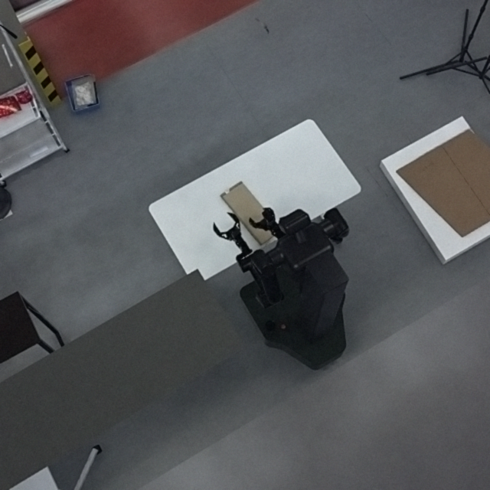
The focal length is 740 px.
Does the width of the blue bin near (89, 101) exceed 40 cm?
a) Yes b) No
b
what is distance between the rack near (19, 124) and the snack bag near (12, 107)
a) 13 cm b) 3 cm c) 27 cm d) 6 cm
a
depth of the snack bag near (12, 107)
a) 1021 cm b) 514 cm
b
What's the distance to the white box near (440, 233) from the camera position?
a) 516 cm b) 161 cm c) 90 cm d) 288 cm
a
